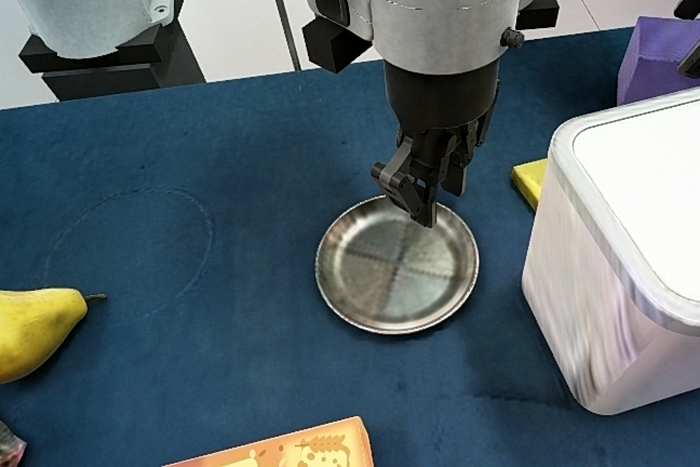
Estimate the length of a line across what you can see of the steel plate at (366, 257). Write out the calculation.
Real span ≈ 14.0 cm
Opposite edges: (315, 256), (477, 276)
Span in pixels = √((477 - 315)² + (276 - 256)²) = 163 px
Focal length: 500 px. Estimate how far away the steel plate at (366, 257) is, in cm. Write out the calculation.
Distance from the camera = focal length · real span / span in pixels = 500 · 14.0 / 163 = 42.9 cm
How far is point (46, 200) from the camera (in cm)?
51.1
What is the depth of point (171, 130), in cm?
56.0
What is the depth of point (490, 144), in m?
0.515
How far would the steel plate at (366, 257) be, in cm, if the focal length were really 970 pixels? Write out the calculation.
Distance from the camera = focal length · real span / span in pixels = 970 · 14.0 / 163 = 83.3 cm
